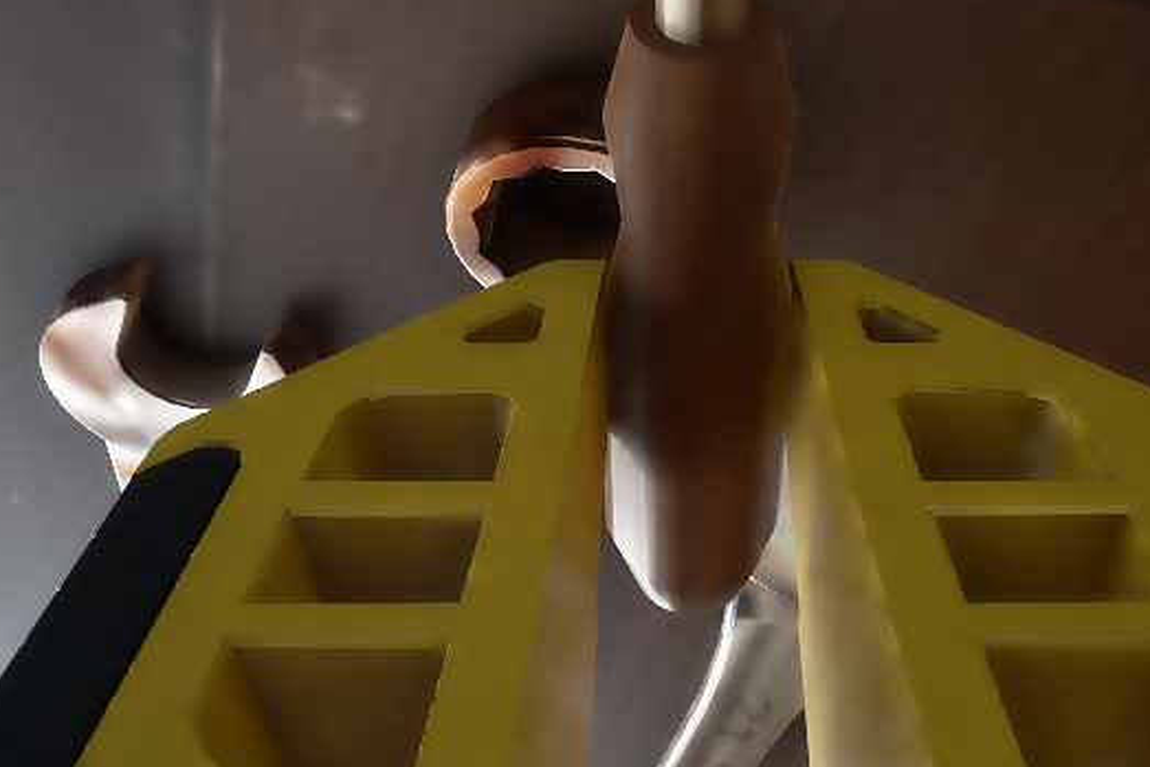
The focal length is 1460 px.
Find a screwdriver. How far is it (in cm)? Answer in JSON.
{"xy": [669, 519], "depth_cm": 12.0}
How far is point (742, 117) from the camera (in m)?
0.094
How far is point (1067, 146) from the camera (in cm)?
15.8
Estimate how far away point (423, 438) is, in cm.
9.7
